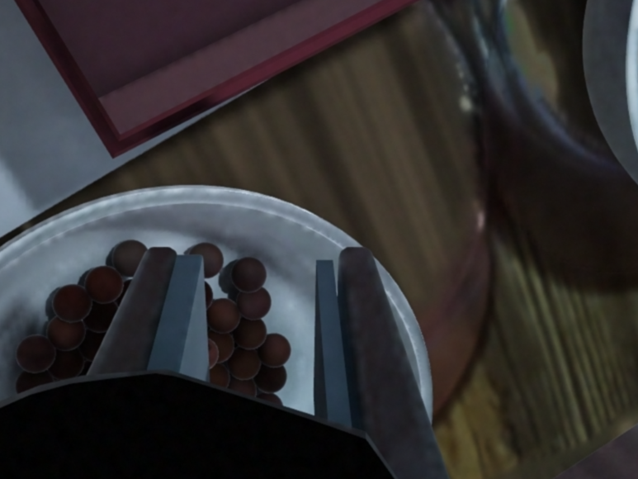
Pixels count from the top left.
Is the dark bead @ (252, 272) nearer to the camera than pixel (140, 367), or the other way round? pixel (140, 367)
How far apart, point to point, are the dark bead @ (252, 272) and pixel (347, 274)? Report lengths in cm. Number only. 9.3
depth of pixel (410, 478)
Report lengths in cm. Number only. 5.9
